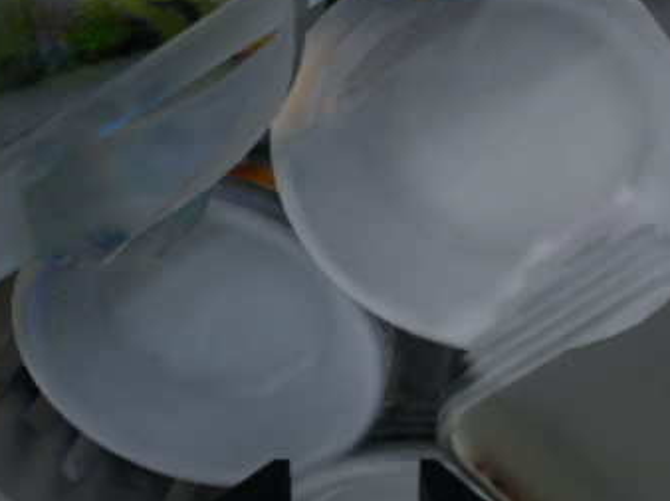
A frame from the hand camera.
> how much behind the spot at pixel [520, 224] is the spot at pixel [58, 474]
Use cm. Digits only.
3.5
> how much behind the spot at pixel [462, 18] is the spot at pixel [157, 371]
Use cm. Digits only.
6.4
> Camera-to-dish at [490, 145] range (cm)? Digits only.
19.7
